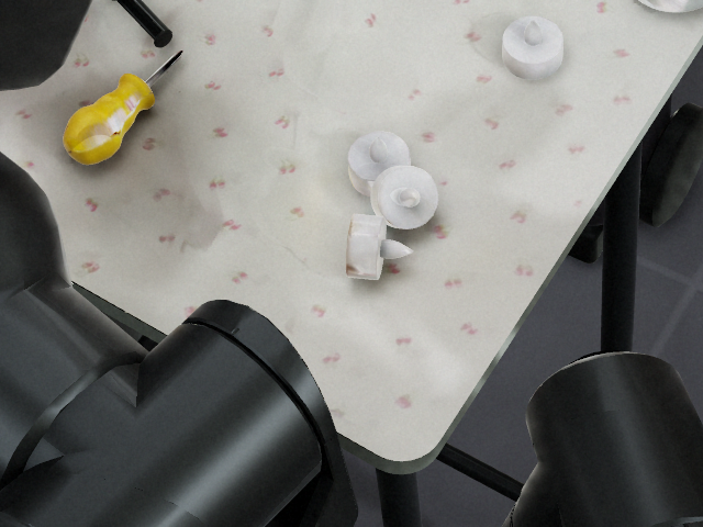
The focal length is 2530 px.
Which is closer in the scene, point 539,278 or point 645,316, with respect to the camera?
point 539,278

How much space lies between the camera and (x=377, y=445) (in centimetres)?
140.9

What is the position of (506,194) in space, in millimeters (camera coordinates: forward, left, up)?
(1491, -92, 41)

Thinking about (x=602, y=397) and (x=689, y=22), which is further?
(x=689, y=22)

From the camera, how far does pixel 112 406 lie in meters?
1.029

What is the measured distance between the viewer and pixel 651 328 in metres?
2.719

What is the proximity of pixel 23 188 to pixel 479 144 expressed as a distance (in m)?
0.482

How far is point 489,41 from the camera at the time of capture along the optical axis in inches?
61.11

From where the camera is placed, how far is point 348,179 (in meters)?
1.503

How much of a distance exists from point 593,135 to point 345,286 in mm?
180

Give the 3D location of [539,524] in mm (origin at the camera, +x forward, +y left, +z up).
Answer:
(1148, -86, -119)

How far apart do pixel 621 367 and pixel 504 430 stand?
5.007 feet

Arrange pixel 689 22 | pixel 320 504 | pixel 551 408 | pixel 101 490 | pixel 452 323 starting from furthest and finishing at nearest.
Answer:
pixel 689 22, pixel 452 323, pixel 551 408, pixel 320 504, pixel 101 490

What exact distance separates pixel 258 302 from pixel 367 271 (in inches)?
2.65

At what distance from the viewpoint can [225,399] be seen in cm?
103.0

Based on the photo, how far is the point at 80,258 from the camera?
1.484m

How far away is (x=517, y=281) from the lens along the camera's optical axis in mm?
1460
